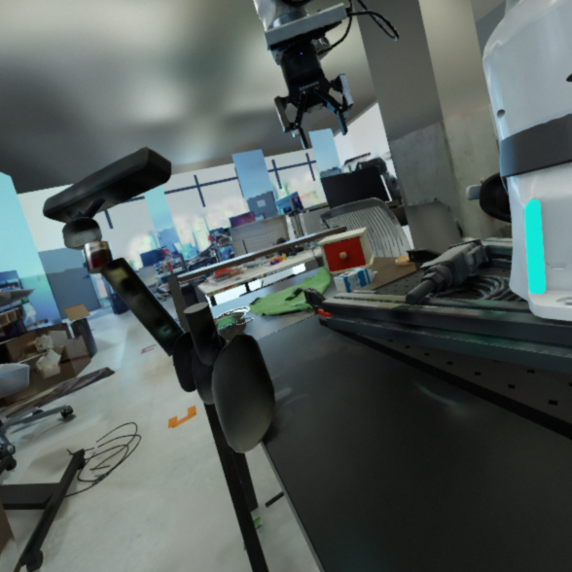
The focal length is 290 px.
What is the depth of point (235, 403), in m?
0.24
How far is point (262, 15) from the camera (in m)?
0.53
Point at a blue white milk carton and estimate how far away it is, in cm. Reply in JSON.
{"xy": [346, 285], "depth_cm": 66.6}
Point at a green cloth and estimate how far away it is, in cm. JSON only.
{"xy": [323, 277], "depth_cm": 81.4}
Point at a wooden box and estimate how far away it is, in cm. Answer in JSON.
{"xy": [357, 251], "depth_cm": 87.5}
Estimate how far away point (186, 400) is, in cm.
179.3
